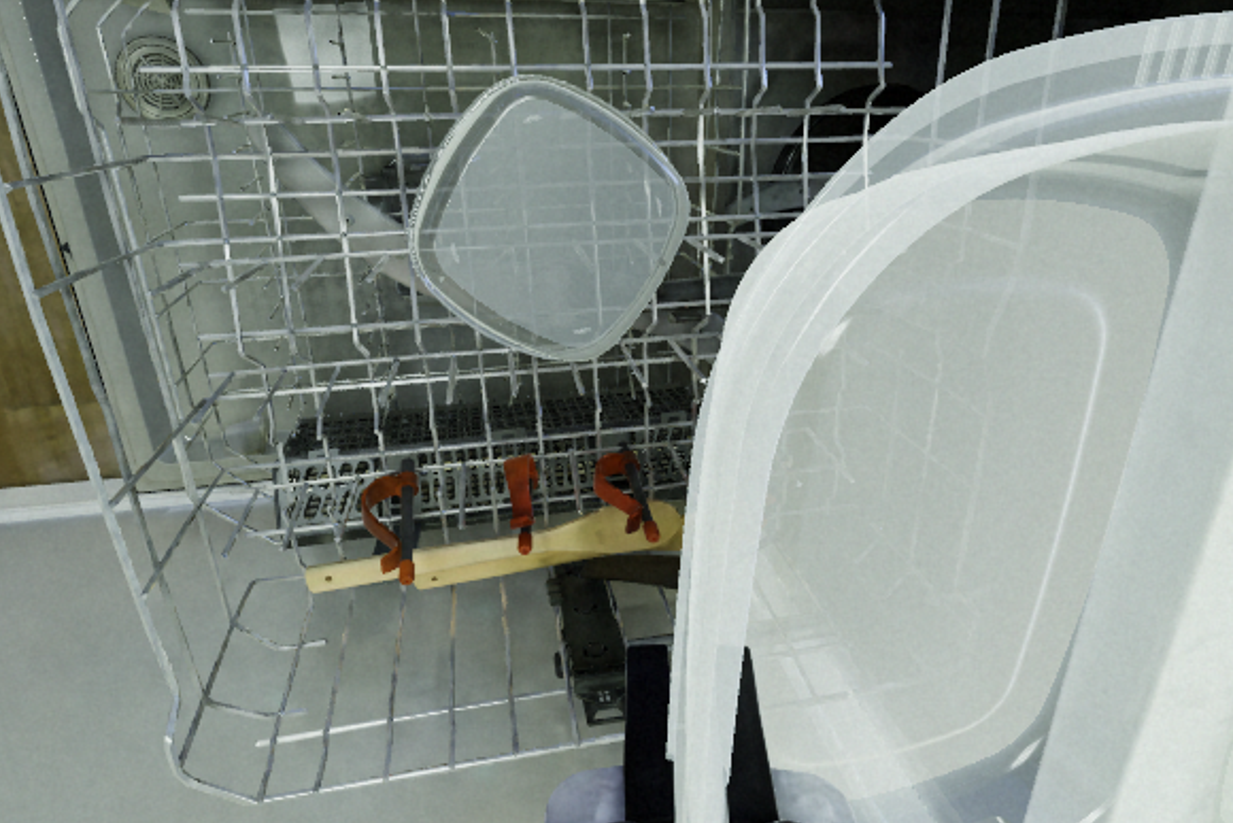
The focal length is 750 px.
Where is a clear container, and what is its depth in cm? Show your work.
Pixel: (553, 281)
Edge pixels: (474, 328), (619, 110)
Size in pixels = sqrt((619 - 474)**2 + (328 - 110)**2) = 262 px
Physical size ~ 15.6 cm
Distance = focal length * physical size / size in pixels = 750 * 15.6 / 262 = 44.7 cm
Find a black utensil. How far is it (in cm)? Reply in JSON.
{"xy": [602, 566], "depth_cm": 63.7}
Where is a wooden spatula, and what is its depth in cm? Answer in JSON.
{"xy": [449, 575], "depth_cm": 62.8}
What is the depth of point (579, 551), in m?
0.644
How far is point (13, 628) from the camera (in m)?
0.783
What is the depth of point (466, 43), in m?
0.820
